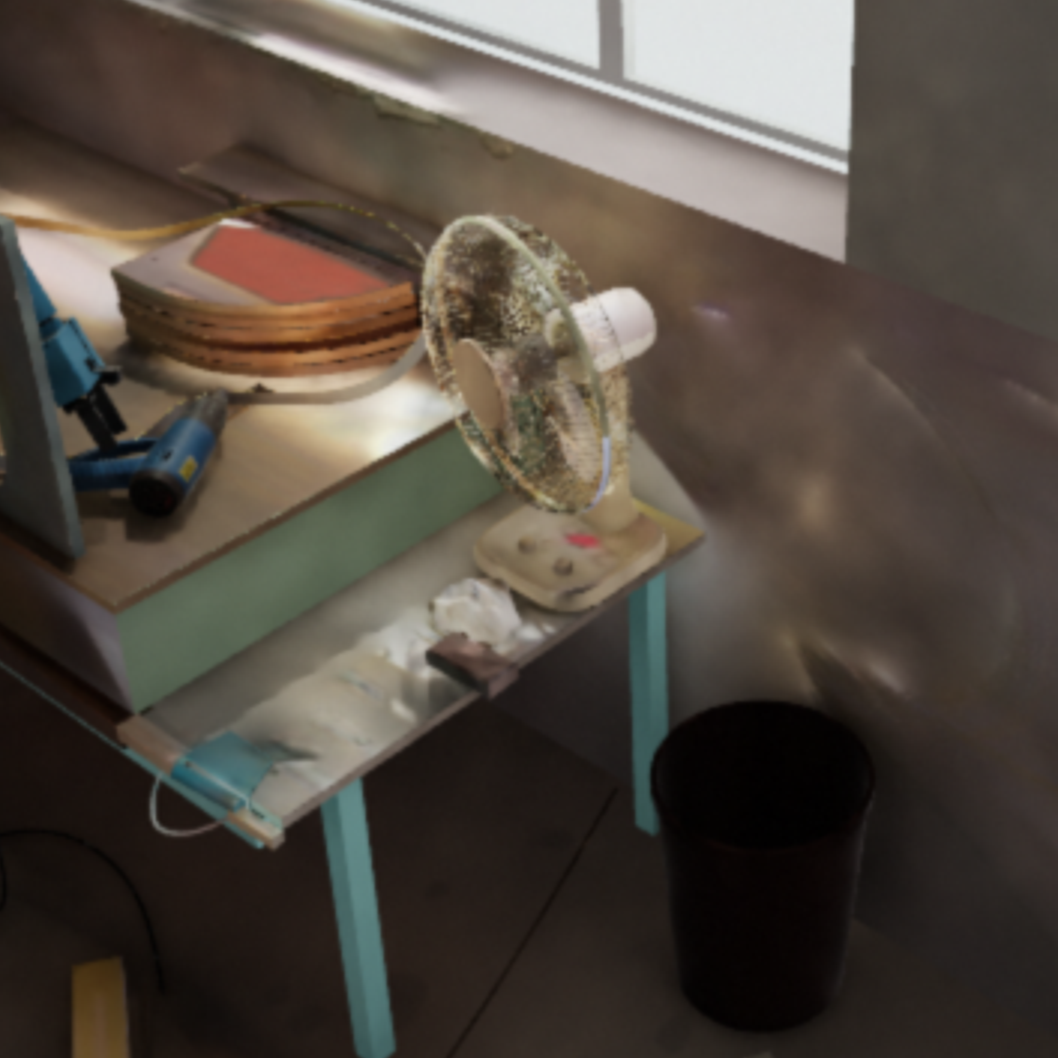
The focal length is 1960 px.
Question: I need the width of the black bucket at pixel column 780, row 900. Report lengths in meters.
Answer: roughly 0.28 m

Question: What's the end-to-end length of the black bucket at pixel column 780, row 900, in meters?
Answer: roughly 0.48 m

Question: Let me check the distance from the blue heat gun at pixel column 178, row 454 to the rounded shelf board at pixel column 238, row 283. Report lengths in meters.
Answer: roughly 0.40 m

